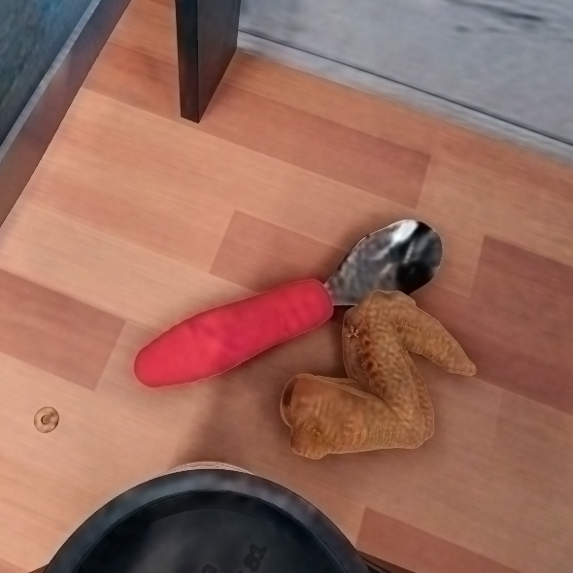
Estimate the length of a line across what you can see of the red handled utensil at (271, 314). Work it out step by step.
True size ≈ 13.0 cm
Edge pixels: (135, 374), (440, 241)
Size in the image = sqrt((440 - 135)^2 + (374 - 241)^2) = 333 px
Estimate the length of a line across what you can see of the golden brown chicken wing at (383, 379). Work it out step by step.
True size ≈ 6.6 cm
Edge pixels: (318, 459), (434, 318)
Size in the image = sqrt((434 - 318)^2 + (459 - 318)^2) = 183 px
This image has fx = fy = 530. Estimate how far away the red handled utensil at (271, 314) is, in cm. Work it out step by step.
Distance = focal length * true size / size in the image = 530 * 13.0 / 333 = 20.7 cm
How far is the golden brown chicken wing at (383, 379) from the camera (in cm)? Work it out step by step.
Distance = focal length * true size / size in the image = 530 * 6.6 / 183 = 19.1 cm
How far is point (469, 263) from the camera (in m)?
0.223
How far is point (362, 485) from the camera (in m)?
0.193
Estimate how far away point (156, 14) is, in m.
0.262
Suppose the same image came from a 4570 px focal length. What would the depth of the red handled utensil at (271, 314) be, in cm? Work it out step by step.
Distance = focal length * true size / size in the image = 4570 * 13.0 / 333 = 178.4 cm
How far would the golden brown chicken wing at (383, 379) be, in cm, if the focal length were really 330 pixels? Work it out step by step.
Distance = focal length * true size / size in the image = 330 * 6.6 / 183 = 11.9 cm
